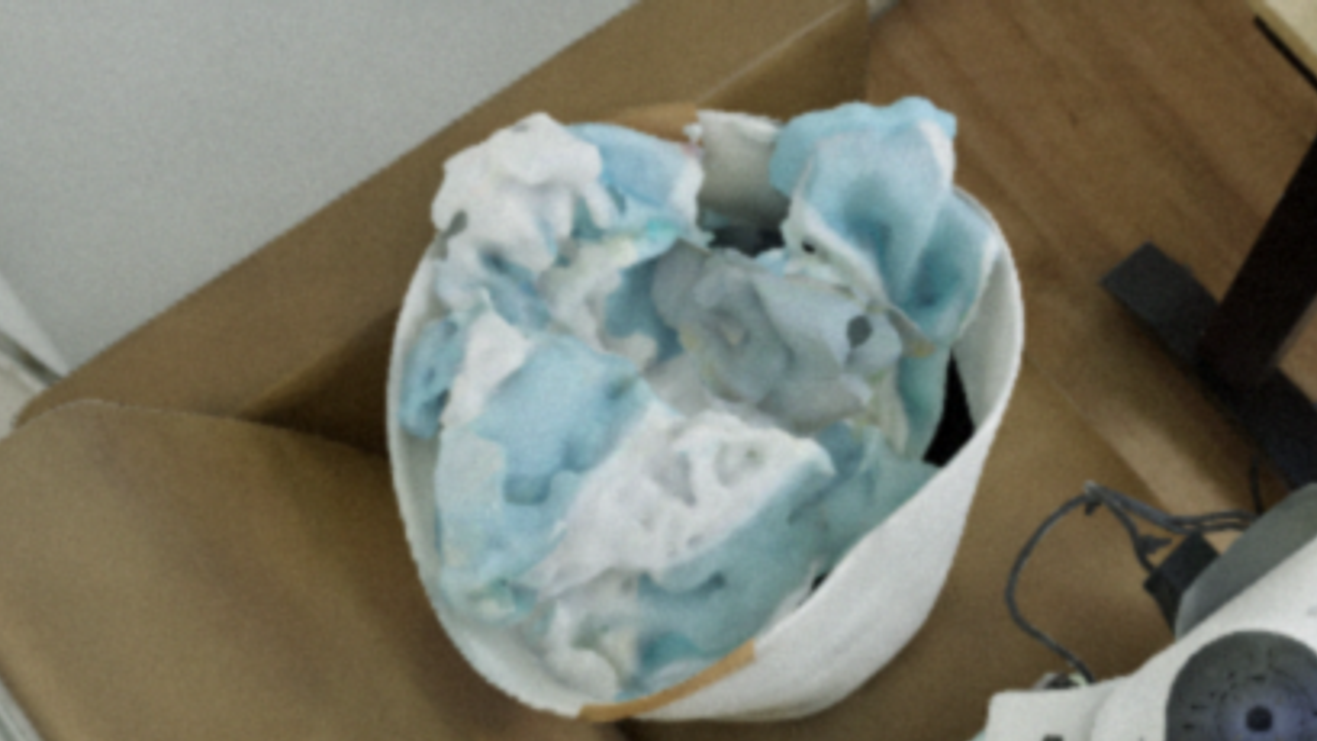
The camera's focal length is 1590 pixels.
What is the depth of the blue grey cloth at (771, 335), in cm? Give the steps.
Actual span ≈ 16.6 cm
Endpoints: (654, 287), (868, 376)
Apparent span = √((868 - 654)² + (376 - 287)²) = 232 px
Depth = focal length × actual span / apparent span = 1590 × 16.6 / 232 = 113.8 cm
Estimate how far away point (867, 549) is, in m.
1.00
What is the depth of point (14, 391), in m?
1.50
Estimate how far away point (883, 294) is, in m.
1.11
